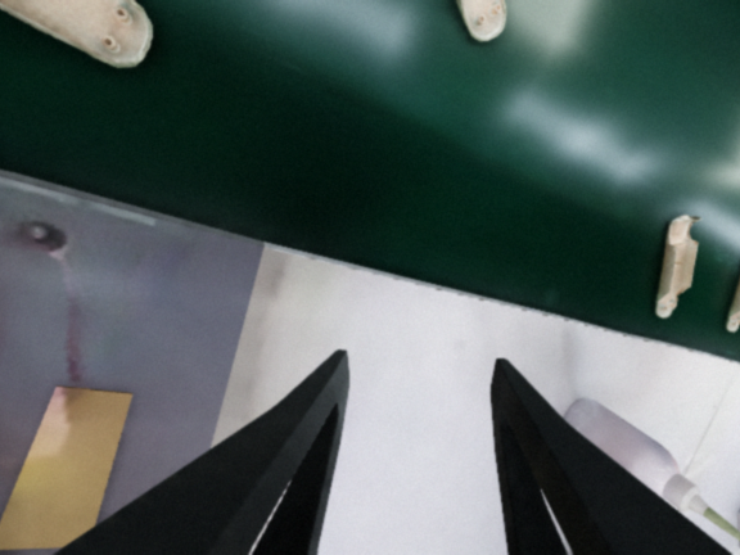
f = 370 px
Find the depth of pixel (712, 215).
around 303 mm
Give an estimate of the distance between pixel (188, 229) and pixel (572, 167).
around 240 mm
Guess how far pixel (572, 167) is from the lens.
around 243 mm
Is pixel (702, 85) or pixel (188, 229) the nearer one?
pixel (188, 229)
what is distance between pixel (702, 85) and pixel (712, 215)
around 116 mm
